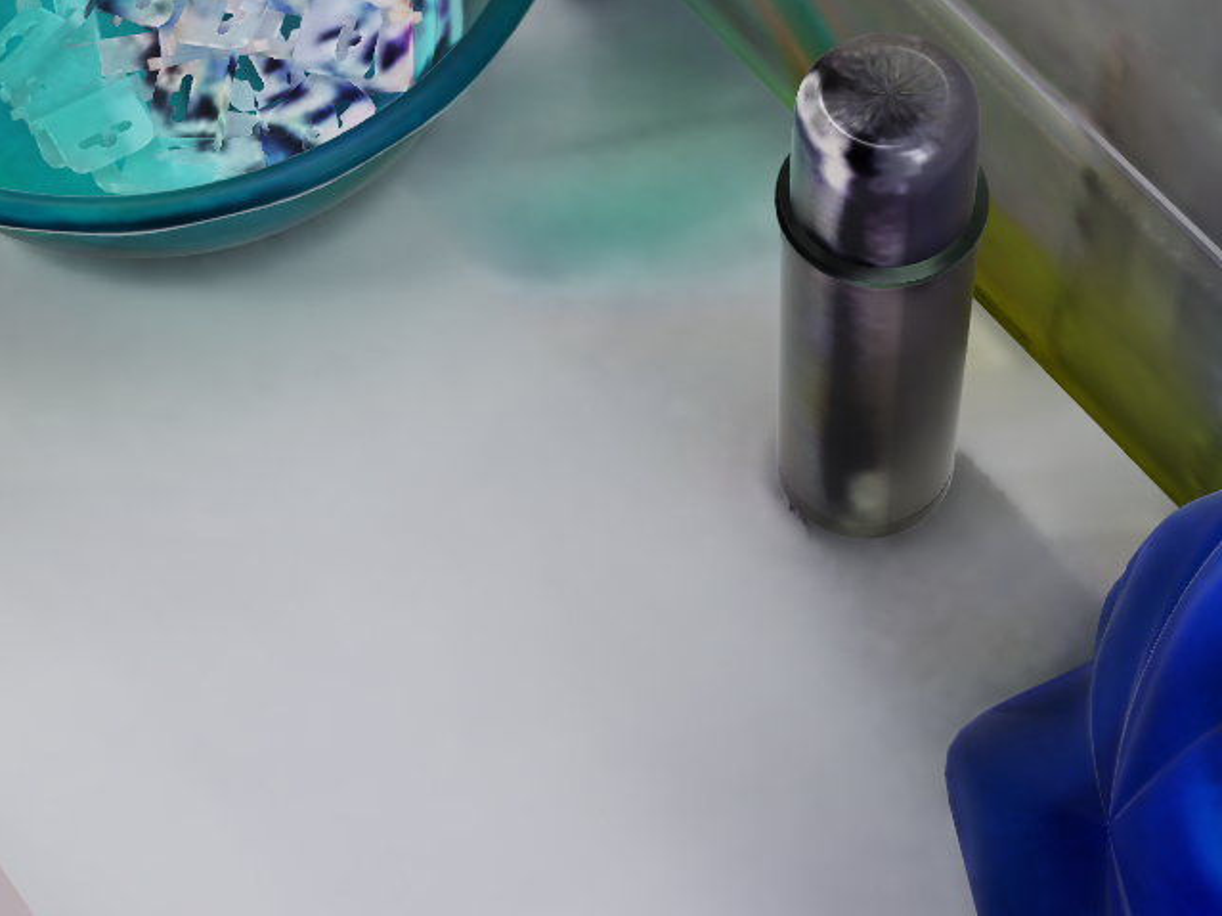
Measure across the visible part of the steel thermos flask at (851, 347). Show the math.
True size ~ 6.7 cm
Opposite edges: (778, 342), (965, 355)
Size in the image = sqrt((965 - 778)**2 + (355 - 342)**2) = 187 px
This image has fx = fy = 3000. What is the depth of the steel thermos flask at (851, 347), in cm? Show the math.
Depth = focal length * true size / size in the image = 3000 * 6.7 / 187 = 107.5 cm
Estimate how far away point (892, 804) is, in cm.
109.5
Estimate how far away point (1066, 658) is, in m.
1.122
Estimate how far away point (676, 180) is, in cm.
125.4
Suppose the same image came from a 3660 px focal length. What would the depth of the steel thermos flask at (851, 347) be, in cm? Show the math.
Depth = focal length * true size / size in the image = 3660 * 6.7 / 187 = 131.1 cm
